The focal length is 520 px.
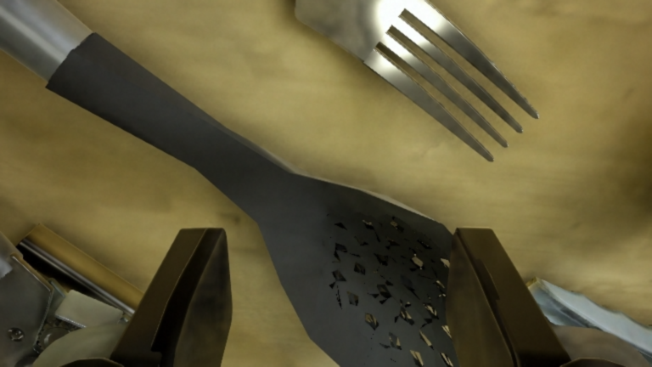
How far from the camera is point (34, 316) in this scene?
0.616 feet

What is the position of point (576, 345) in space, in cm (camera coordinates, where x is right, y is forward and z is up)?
(3.4, 7.2, -2.2)

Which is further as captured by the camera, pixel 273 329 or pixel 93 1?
pixel 273 329

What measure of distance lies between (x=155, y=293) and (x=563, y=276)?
0.626ft

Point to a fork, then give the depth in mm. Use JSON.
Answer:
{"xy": [365, 21], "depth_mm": 150}

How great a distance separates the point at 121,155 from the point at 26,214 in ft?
0.172

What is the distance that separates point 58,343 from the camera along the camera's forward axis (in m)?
0.072

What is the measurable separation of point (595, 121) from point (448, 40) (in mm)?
64

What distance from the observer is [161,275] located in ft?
0.271

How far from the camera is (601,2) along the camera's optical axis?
0.486ft

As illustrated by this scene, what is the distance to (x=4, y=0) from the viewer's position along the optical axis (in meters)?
0.122

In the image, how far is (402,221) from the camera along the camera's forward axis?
0.190 meters

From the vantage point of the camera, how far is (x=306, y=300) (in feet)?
0.653

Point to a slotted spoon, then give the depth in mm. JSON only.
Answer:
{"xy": [258, 177], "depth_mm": 168}

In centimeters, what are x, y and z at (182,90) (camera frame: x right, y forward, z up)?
(-4.6, 16.7, 3.0)

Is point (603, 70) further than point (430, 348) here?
No

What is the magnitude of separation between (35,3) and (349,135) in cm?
9.7

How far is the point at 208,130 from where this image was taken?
154 millimetres

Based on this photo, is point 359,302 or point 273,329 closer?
point 359,302
